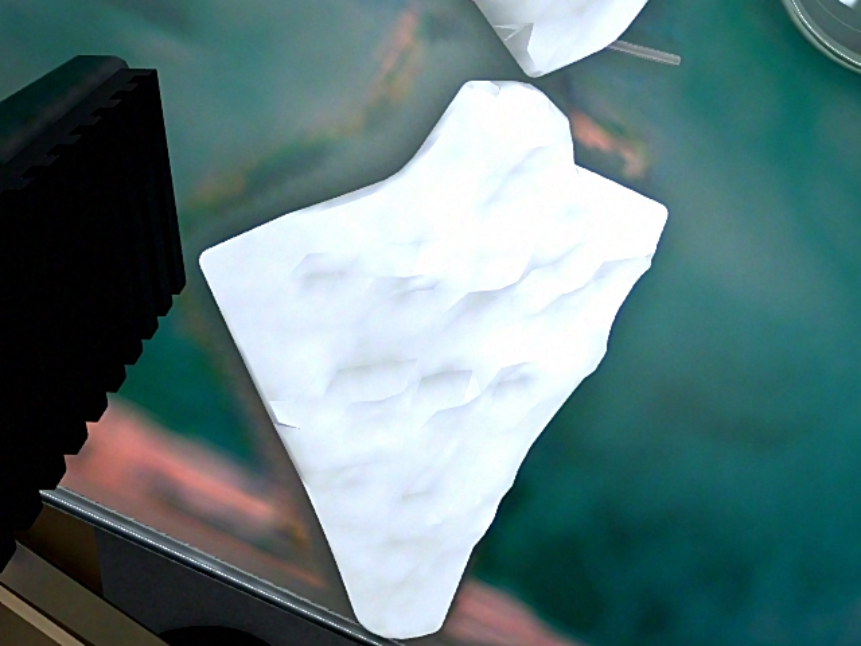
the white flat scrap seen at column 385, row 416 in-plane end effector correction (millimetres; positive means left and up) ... (37, -91)
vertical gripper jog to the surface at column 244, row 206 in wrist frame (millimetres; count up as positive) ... -49
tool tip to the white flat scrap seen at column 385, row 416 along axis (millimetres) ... 90
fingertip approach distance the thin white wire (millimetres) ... 135
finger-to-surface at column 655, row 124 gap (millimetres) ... 145
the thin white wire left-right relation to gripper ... right
